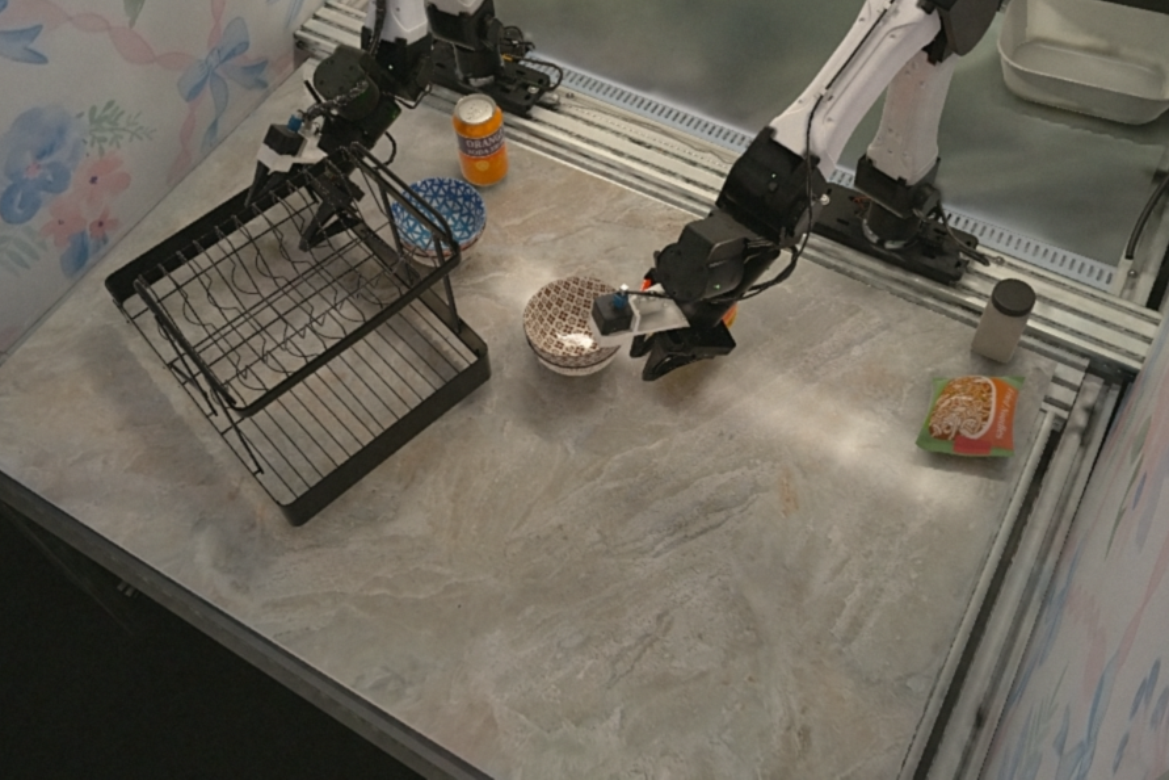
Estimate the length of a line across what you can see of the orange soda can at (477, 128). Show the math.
Physical size ~ 12.3 cm
Endpoints: (473, 94), (486, 186)
Size in pixels = sqrt((486 - 473)**2 + (186 - 94)**2) = 93 px
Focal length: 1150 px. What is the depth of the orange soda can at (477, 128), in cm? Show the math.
Depth = focal length * physical size / size in pixels = 1150 * 12.3 / 93 = 152.1 cm
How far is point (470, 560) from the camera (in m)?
1.216
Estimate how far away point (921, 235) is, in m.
1.395
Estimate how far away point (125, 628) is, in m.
1.955
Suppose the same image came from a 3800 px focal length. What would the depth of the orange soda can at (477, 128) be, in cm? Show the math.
Depth = focal length * physical size / size in pixels = 3800 * 12.3 / 93 = 502.6 cm
